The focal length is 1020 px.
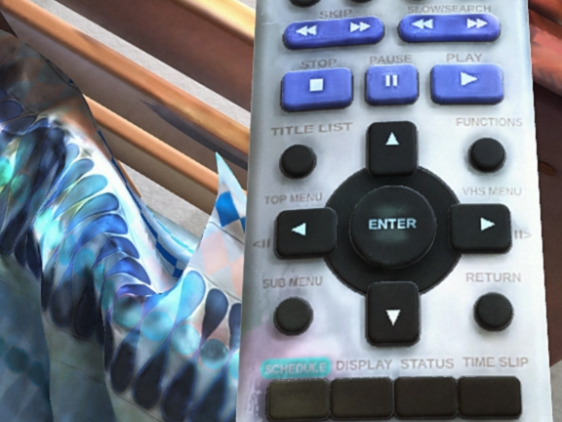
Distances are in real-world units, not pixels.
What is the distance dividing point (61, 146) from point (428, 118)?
51.9 cm

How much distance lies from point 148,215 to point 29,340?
130mm

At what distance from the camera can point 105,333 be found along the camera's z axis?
59.9 centimetres

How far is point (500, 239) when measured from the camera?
0.16m

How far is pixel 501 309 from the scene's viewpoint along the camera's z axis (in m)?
0.16

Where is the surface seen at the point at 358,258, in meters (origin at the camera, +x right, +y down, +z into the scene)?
(0.013, 0.008, 0.167)

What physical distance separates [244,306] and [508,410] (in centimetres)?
4.6

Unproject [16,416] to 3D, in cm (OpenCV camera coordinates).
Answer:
(-17.5, 13.6, 67.9)

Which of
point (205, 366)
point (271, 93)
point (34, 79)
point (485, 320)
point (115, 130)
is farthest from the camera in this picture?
point (115, 130)

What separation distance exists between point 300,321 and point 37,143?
0.54 m

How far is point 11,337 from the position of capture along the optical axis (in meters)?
0.69

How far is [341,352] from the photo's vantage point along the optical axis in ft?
0.53

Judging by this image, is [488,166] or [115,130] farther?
[115,130]

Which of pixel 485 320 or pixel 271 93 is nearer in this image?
pixel 485 320

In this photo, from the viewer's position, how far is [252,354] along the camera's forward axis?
16.5 centimetres

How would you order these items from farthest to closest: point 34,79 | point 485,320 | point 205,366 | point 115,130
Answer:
point 115,130 → point 34,79 → point 205,366 → point 485,320

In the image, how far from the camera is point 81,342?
2.058ft

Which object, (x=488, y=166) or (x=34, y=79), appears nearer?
(x=488, y=166)

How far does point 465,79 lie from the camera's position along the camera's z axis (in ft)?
0.57

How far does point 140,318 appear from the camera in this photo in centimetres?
58.0

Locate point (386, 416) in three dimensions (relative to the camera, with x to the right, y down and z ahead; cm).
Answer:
(1.6, 3.2, 15.6)
